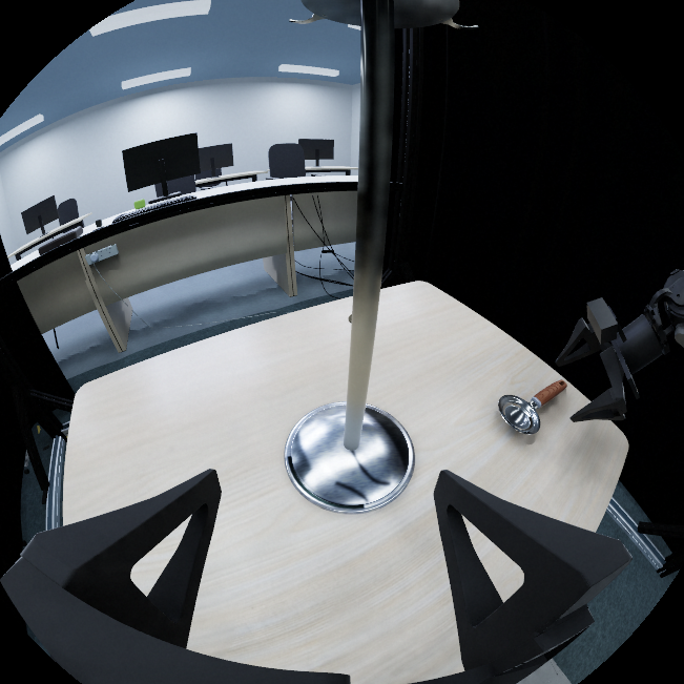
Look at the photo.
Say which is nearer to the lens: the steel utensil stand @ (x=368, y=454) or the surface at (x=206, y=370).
the steel utensil stand @ (x=368, y=454)
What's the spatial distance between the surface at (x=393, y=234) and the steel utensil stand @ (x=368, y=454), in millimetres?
1331 millimetres
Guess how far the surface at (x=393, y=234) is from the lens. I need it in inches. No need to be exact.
55 inches
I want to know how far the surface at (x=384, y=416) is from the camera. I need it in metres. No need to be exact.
0.34 metres
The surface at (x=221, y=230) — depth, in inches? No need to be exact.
54 inches
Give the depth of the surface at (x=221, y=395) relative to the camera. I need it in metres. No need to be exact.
0.36 metres
